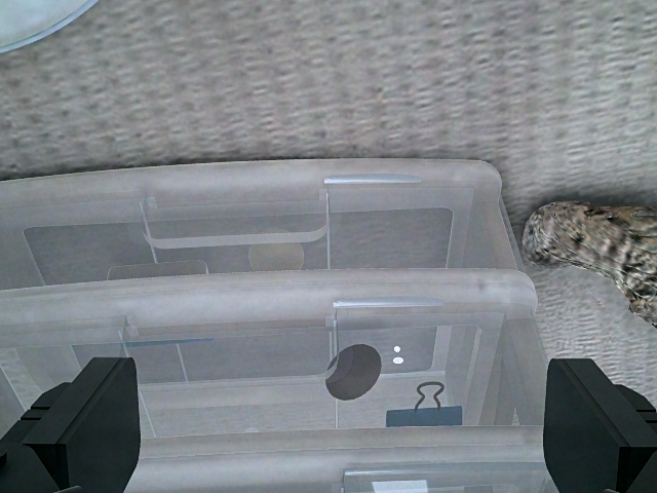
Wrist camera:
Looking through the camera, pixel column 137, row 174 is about 30 cm away.
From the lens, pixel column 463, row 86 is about 29 cm away.
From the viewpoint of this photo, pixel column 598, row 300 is 38 cm away.
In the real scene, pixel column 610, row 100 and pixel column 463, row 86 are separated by 6 cm, point to point.
